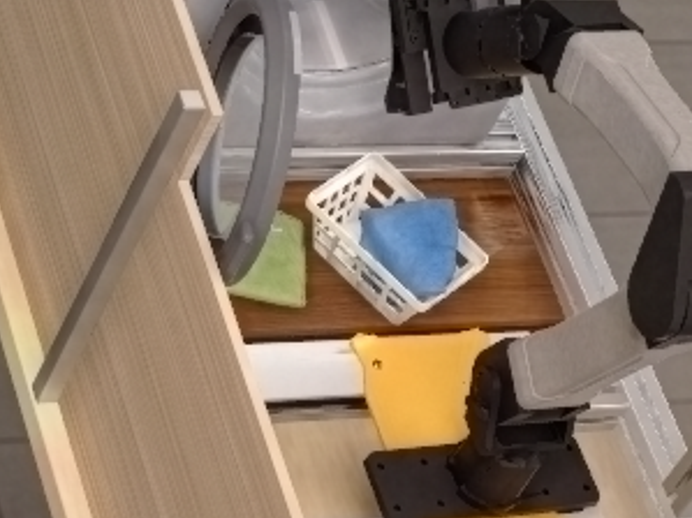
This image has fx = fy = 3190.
How distant is the white basket at 343,260 from the point at 385,42?

0.7 feet

Please report the distance between the lens and the white basket at 343,260.

9.4 feet

distance camera the point at 563,327

8.0 feet

Please report the distance between the lens and the point at 267,123.

8.2 feet

